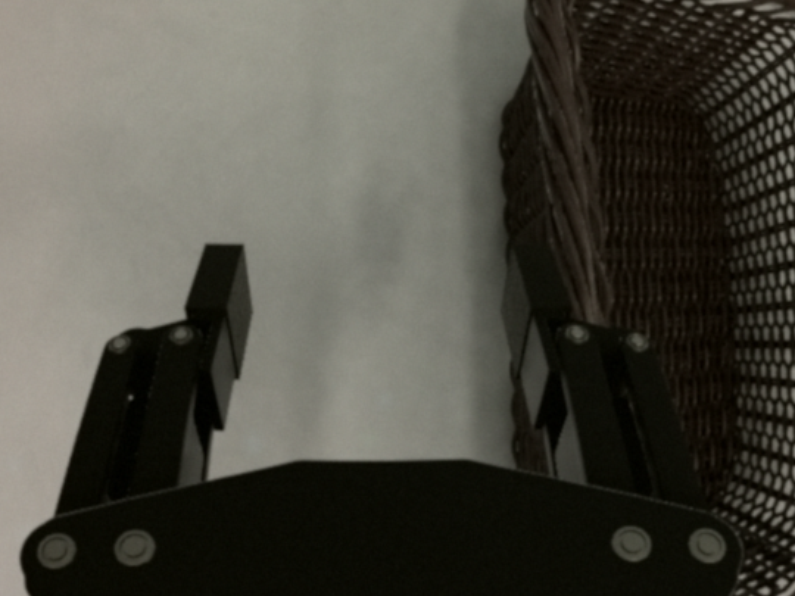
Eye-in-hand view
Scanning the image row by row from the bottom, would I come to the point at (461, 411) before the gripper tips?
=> Yes.
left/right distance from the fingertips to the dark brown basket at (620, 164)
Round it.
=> 13 centimetres right.
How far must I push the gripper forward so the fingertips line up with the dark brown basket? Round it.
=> Approximately 19 centimetres.
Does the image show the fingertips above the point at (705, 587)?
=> Yes.
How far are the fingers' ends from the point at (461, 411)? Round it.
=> Approximately 19 centimetres.
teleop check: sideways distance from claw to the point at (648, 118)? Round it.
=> 15 centimetres right.
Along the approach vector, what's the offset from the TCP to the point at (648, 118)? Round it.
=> Approximately 21 centimetres.
